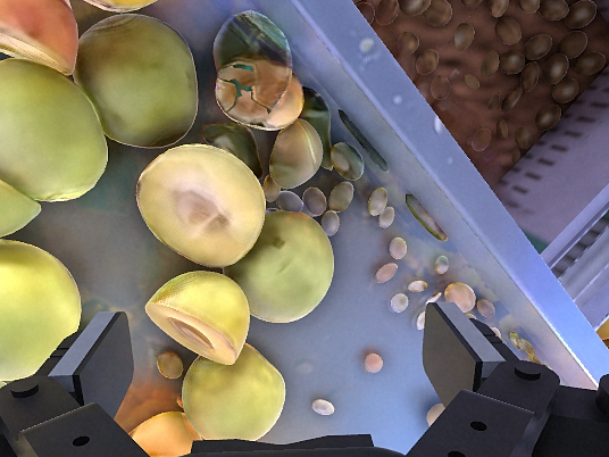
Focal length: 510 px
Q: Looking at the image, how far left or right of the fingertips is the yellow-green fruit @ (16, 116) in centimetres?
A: left by 9.8 cm
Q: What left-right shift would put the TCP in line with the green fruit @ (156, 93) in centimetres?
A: left by 4.8 cm
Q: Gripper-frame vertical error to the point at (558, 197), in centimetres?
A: down by 2.5 cm
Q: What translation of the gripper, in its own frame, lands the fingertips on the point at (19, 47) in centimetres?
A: left by 9.0 cm, up by 8.2 cm, forward by 6.2 cm
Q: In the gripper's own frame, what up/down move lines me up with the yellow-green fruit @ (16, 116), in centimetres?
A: up by 5.8 cm
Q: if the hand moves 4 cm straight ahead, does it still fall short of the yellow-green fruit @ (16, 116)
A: yes
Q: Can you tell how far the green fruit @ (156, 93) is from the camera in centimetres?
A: 20.9 cm
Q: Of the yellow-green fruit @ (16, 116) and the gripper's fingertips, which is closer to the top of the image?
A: the yellow-green fruit @ (16, 116)
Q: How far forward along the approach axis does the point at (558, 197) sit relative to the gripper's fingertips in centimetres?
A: 32.5 cm
